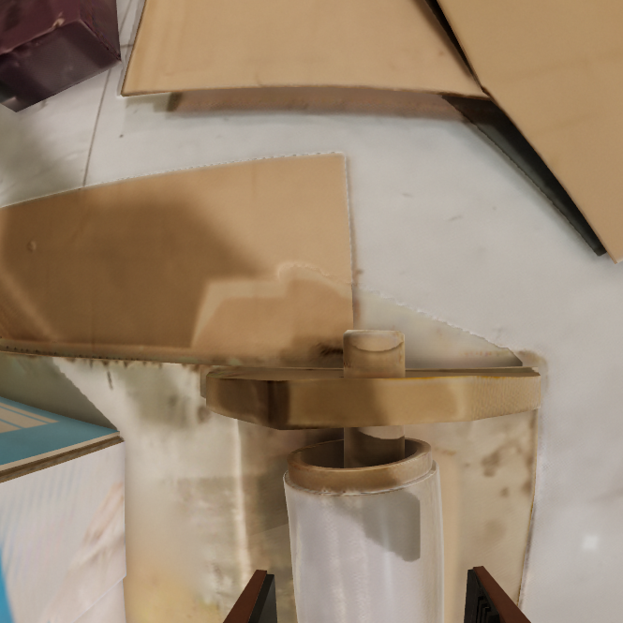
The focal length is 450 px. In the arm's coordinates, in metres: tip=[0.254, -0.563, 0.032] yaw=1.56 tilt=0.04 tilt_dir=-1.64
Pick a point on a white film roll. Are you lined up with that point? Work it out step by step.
White film roll: at (362, 616)
Spot straight below the gripper: (370, 576)
Gap right in the image ≈ -0.004 m
Gap up in the image ≈ -0.022 m
Image right, in the arm's axes = (cos(yaw), sin(yaw)) = (cos(1.56), sin(1.56)) = (0.011, 1.000)
Image up, in the arm's axes = (-sin(yaw), cos(yaw)) = (-1.000, 0.011)
Move = gap right × image right + gap up × image up = -0.004 × (0.011, 1.000) + (-0.022) × (-1.000, 0.011) = (0.022, -0.004) m
New position = tip + move = (0.254, -0.563) + (0.022, -0.004) = (0.276, -0.567) m
Length of the move = √(0.022² + (-0.004)²) = 0.022 m
Lined up (within 0.02 m)? 0.022 ≥ 0.02, so no
